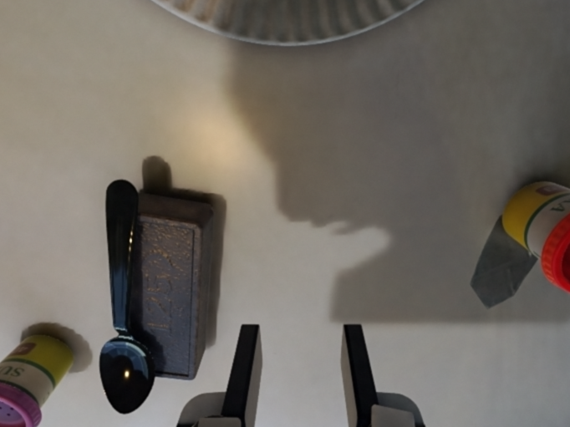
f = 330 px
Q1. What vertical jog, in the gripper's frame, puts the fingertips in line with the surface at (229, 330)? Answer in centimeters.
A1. Down: 8.4 cm.

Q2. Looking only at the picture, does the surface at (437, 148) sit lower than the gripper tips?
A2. Nope.

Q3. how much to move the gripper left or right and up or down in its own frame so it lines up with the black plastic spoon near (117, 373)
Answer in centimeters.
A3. Left: 12.4 cm / down: 8.9 cm.

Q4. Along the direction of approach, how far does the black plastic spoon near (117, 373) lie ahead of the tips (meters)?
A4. 0.059 m.

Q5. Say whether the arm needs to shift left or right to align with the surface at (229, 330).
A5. Left.

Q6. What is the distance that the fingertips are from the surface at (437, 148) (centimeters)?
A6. 13.6 cm.

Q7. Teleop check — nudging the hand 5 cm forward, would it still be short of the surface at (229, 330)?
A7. Yep.

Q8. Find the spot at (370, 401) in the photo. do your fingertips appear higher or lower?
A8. Higher.

